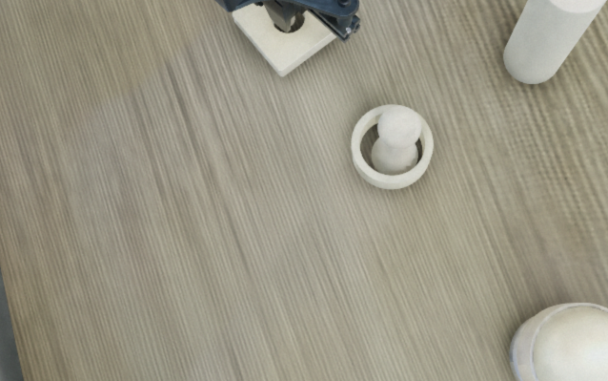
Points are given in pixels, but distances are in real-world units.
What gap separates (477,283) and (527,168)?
65mm

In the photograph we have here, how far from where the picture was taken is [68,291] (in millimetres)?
402

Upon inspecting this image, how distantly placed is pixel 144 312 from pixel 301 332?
0.081 m

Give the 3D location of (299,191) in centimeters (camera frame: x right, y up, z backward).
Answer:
(-0.2, 0.0, -40.3)

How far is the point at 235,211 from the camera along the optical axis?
404 mm

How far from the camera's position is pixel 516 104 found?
1.326ft

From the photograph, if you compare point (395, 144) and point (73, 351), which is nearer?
point (395, 144)

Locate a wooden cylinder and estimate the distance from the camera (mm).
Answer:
(555, 17), 327 mm

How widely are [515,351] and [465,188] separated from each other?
0.276 ft

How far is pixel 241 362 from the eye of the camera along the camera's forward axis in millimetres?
388

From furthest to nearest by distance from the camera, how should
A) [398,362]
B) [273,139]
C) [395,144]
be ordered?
[273,139] → [398,362] → [395,144]

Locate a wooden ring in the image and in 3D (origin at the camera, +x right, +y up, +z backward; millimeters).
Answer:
(403,180), at (49, 5, -384)

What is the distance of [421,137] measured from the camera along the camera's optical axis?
1.298 feet

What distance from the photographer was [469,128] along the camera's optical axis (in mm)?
403

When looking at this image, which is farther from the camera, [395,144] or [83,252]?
[83,252]

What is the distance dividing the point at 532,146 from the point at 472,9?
82 millimetres

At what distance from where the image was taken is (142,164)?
16.23 inches

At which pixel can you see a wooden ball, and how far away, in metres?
(601, 344), 0.303 metres

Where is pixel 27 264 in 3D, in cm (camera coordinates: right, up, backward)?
(-14.4, -3.8, -40.6)

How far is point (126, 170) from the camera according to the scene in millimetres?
412
